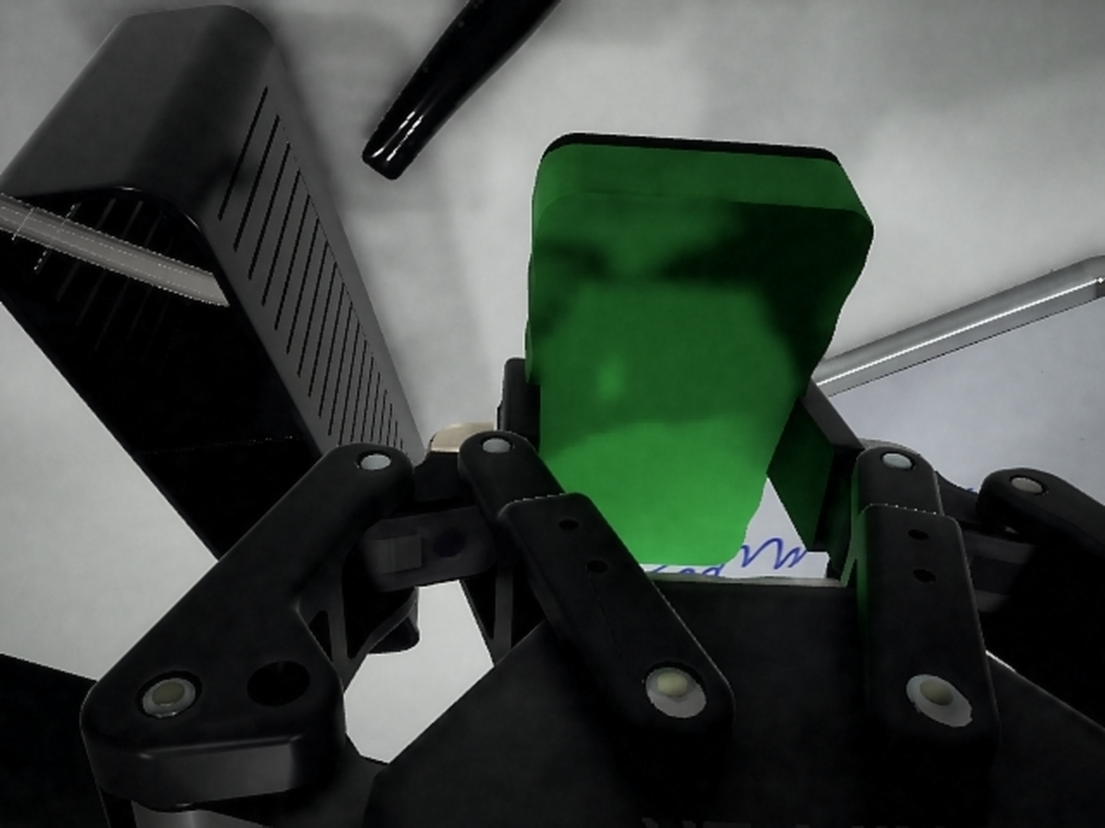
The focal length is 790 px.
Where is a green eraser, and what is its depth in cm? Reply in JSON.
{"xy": [674, 407], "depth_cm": 15.6}
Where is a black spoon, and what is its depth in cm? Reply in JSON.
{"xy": [427, 112], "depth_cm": 28.2}
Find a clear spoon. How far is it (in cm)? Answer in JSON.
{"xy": [175, 276], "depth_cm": 23.8}
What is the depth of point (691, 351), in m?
0.145
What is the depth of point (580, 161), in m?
0.128
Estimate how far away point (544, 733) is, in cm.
7.8
